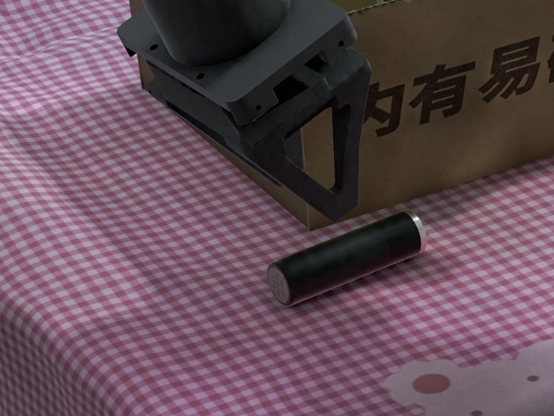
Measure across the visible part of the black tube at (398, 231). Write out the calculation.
True size ≈ 2.1 cm
Edge pixels: (392, 215), (409, 257)
Apparent size = sqrt((409 - 392)^2 + (257 - 215)^2) = 45 px
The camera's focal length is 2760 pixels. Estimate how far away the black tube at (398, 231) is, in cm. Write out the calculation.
Distance = focal length * true size / apparent size = 2760 * 2.1 / 45 = 128.8 cm
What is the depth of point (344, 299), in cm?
124.2
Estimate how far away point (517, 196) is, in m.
1.319
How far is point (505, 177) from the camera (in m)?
1.338
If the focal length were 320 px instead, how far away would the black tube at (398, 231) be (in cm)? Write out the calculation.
Distance = focal length * true size / apparent size = 320 * 2.1 / 45 = 14.9 cm
